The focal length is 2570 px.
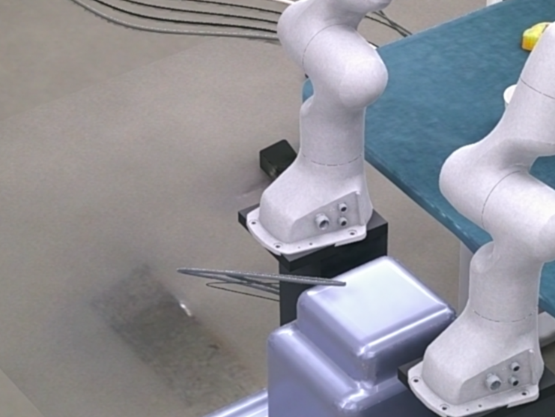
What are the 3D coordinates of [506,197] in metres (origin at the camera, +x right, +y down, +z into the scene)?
(0.349, -0.017, 3.903)

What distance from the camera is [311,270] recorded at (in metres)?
4.493

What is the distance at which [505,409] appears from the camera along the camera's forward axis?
4088 millimetres

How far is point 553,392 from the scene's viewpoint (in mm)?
4132

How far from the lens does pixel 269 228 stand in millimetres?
4434

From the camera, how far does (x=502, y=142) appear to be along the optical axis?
390.3cm

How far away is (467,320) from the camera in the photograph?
13.388ft

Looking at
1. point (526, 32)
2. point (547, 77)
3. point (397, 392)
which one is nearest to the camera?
point (547, 77)

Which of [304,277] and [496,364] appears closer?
[496,364]

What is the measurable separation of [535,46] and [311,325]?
68.8 cm

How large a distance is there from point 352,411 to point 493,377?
0.895 ft

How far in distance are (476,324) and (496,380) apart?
94 millimetres

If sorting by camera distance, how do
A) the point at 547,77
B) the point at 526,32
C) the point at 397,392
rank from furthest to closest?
1. the point at 526,32
2. the point at 397,392
3. the point at 547,77

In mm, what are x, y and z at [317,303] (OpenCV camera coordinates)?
(66, 158, 4284)

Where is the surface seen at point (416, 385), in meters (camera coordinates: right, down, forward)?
(0.222, 0.284, 4.118)

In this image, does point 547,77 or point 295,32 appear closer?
point 547,77

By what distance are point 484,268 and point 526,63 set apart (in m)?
0.334

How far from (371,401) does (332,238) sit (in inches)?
13.57

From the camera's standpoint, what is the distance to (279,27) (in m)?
4.347

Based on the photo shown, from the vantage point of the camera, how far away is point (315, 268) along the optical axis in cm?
447.7

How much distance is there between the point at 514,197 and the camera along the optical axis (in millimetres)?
3897

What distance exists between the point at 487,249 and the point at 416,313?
274 mm

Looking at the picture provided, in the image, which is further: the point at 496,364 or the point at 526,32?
the point at 526,32
